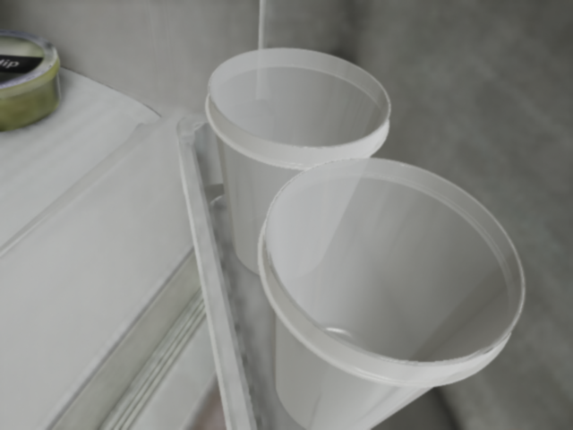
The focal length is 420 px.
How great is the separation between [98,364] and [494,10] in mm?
275

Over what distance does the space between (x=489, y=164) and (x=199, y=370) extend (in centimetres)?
24.5

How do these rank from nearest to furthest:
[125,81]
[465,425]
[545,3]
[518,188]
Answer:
[545,3], [518,188], [465,425], [125,81]

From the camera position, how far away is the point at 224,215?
312 mm

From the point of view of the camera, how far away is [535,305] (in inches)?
6.46

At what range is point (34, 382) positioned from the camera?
0.244m

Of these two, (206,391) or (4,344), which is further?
(206,391)

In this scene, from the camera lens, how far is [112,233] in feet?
1.058

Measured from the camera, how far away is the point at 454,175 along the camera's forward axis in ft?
0.655

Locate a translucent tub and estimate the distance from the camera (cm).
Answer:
(361, 319), 24.3 cm

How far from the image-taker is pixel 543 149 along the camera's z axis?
0.151 metres

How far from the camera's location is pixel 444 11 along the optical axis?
0.191m

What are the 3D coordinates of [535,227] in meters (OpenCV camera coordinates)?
(0.094, 0.005, 0.159)

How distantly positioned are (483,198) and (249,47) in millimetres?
246

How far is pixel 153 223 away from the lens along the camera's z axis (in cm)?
33.3

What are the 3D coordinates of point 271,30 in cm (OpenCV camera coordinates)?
(-0.9, -11.6, 26.4)

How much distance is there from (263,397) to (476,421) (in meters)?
0.108

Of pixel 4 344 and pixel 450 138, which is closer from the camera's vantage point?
pixel 450 138
